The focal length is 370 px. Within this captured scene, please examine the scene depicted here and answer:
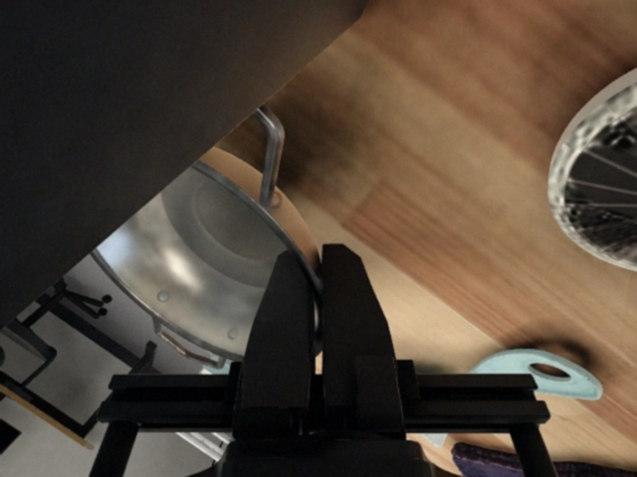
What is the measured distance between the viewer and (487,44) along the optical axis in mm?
82

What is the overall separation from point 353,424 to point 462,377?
0.098 ft

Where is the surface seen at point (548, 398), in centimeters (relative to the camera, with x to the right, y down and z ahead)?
(9.6, 6.7, 15.4)

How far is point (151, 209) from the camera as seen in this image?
0.145 m

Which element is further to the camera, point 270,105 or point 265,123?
point 270,105

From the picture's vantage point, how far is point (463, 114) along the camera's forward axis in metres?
0.094

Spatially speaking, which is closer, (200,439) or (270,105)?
(270,105)

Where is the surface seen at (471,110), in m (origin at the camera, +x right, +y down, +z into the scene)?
(0.038, -0.032, 0.092)

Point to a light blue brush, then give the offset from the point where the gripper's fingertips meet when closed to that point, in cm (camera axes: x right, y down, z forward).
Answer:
(578, 381), offset (9.0, 3.8, 0.8)

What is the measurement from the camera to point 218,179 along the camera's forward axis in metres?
0.085

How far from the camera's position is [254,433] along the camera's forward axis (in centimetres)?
7.6

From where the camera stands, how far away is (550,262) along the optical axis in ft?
0.364

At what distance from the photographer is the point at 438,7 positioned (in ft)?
0.266

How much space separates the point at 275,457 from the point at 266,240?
96mm

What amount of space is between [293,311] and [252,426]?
2.8cm

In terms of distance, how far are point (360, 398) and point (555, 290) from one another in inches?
3.09

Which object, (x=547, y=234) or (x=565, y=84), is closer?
(x=565, y=84)

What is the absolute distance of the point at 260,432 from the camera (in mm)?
76
